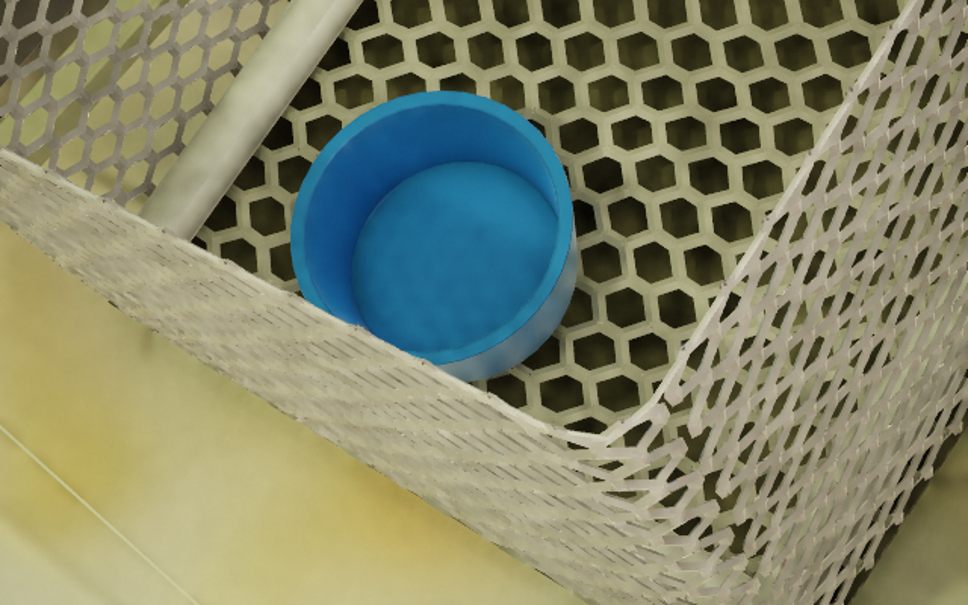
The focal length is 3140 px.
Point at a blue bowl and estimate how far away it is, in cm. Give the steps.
Pixel: (495, 274)
Edge pixels: (316, 158), (574, 289)
Size in pixels = √((574 − 316)² + (289 − 158)²) = 289 px
Real size ≈ 11.7 cm
Distance = focal length × real size / size in pixels = 3140 × 11.7 / 289 = 127.1 cm
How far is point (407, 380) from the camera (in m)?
0.937
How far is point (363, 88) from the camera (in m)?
1.365
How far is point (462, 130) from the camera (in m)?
1.282
